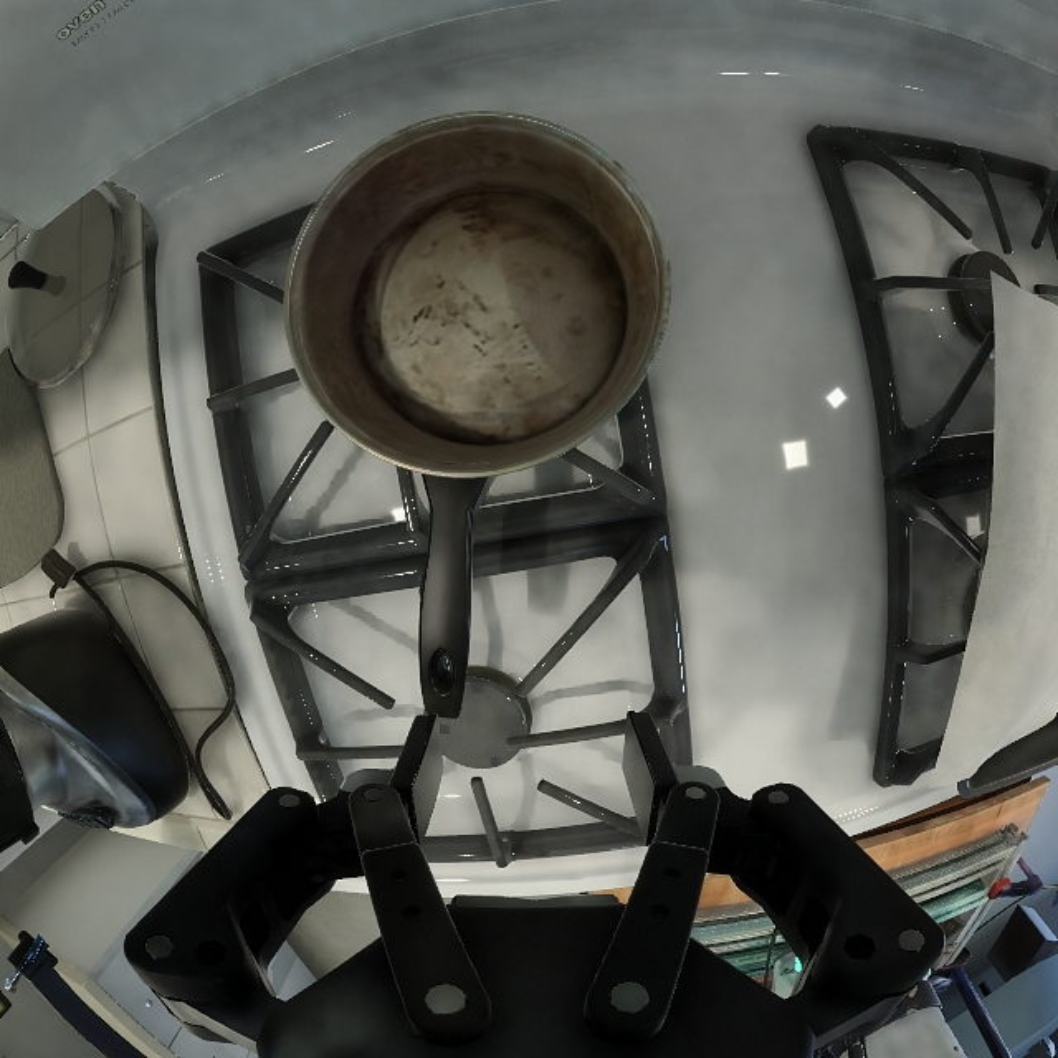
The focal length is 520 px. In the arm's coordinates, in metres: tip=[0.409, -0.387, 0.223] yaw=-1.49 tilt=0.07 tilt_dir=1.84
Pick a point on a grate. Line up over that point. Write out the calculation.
Grate: pixel (827, 144)
Going straight down, the gripper lands at: (551, 578)
Error right in the image ≈ 0.173 m
Error up in the image ≈ 0.279 m
Image right, in the arm's axes = (cos(yaw), sin(yaw)) = (cos(-1.49), sin(-1.49)) = (0.081, -0.997)
Image up, in the arm's axes = (-sin(yaw), cos(yaw)) = (0.997, 0.081)
Move = error right × image right + error up × image up = 0.173 × (0.081, -0.997) + 0.279 × (0.997, 0.081) = (0.292, -0.150) m
Goal = tip + move = (0.409, -0.387) + (0.292, -0.150) = (0.701, -0.537) m
Distance to move = √(0.292² + (-0.150)²) = 0.328 m
Lined up before moving (within 0.02 m)? 0.328 ≥ 0.02, so no
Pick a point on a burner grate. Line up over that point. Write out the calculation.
Burner grate: pixel (653, 544)
Going straight down, the gripper lands at: (551, 578)
Error right in the image ≈ 0.055 m
Error up in the image ≈ 0.033 m
Image right, in the arm's axes = (cos(yaw), sin(yaw)) = (cos(-1.49), sin(-1.49)) = (0.081, -0.997)
Image up, in the arm's axes = (-sin(yaw), cos(yaw)) = (0.997, 0.081)
Move = error right × image right + error up × image up = 0.055 × (0.081, -0.997) + 0.033 × (0.997, 0.081) = (0.037, -0.052) m
Goal = tip + move = (0.409, -0.387) + (0.037, -0.052) = (0.446, -0.439) m
Distance to move = √(0.037² + (-0.052)²) = 0.064 m
Lined up before moving (within 0.02 m)? 0.064 ≥ 0.02, so no
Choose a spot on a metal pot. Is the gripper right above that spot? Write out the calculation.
Metal pot: pixel (500, 318)
Going straight down, the gripper lands at: (551, 578)
Error right in the image ≈ -0.023 m
Error up in the image ≈ 0.146 m
Image right, in the arm's axes = (cos(yaw), sin(yaw)) = (cos(-1.49), sin(-1.49)) = (0.081, -0.997)
Image up, in the arm's axes = (-sin(yaw), cos(yaw)) = (0.997, 0.081)
Move = error right × image right + error up × image up = -0.023 × (0.081, -0.997) + 0.146 × (0.997, 0.081) = (0.144, 0.035) m
Goal = tip + move = (0.409, -0.387) + (0.144, 0.035) = (0.553, -0.352) m
Distance to move = √(0.144² + 0.035²) = 0.148 m
Lined up (within 0.02 m)? 0.148 ≥ 0.02, so no
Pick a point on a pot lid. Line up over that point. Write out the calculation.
Pot lid: pixel (73, 253)
Going straight down, the gripper lands at: (551, 578)
Error right in the image ≈ -0.337 m
Error up in the image ≈ 0.242 m
Image right, in the arm's axes = (cos(yaw), sin(yaw)) = (cos(-1.49), sin(-1.49)) = (0.081, -0.997)
Image up, in the arm's axes = (-sin(yaw), cos(yaw)) = (0.997, 0.081)
Move = error right × image right + error up × image up = -0.337 × (0.081, -0.997) + 0.242 × (0.997, 0.081) = (0.214, 0.356) m
Goal = tip + move = (0.409, -0.387) + (0.214, 0.356) = (0.623, -0.031) m
Distance to move = √(0.214² + 0.356²) = 0.415 m
Lined up before moving (within 0.02 m)? 0.415 ≥ 0.02, so no
